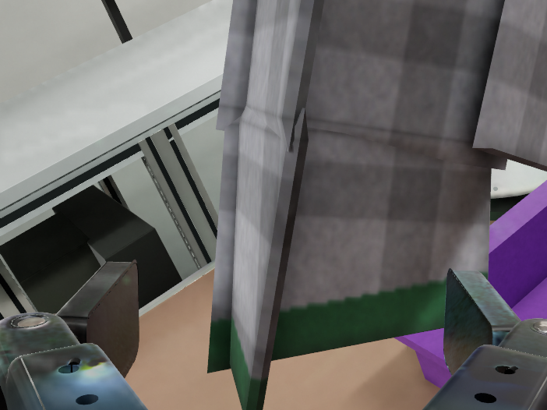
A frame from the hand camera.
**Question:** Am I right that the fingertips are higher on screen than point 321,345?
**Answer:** Yes

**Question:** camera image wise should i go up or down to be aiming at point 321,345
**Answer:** Down

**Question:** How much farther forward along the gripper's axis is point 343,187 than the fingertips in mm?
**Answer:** 17 millimetres

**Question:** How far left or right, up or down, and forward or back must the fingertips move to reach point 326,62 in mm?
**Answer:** Right: 7 millimetres, up: 57 millimetres, forward: 15 millimetres

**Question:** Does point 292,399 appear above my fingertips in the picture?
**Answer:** No

